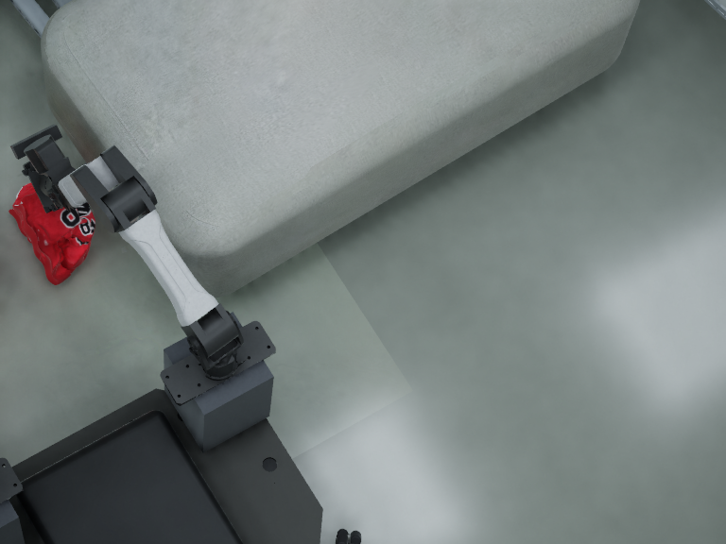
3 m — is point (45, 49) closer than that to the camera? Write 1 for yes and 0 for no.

0

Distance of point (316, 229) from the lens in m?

4.36

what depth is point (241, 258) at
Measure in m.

4.24

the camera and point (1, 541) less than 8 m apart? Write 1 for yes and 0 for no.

1

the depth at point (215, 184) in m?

4.17

